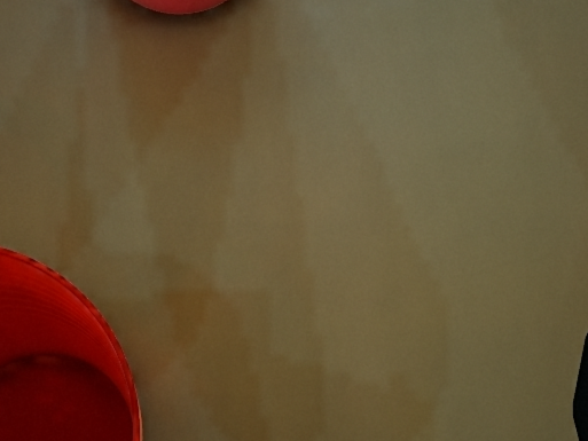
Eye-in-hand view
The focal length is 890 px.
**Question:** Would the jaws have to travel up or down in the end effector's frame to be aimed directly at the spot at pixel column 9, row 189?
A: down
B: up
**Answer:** A

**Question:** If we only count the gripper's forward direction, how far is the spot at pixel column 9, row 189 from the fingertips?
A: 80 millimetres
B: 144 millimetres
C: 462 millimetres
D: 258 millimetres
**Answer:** B

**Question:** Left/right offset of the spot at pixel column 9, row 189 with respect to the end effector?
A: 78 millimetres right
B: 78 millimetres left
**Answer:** B

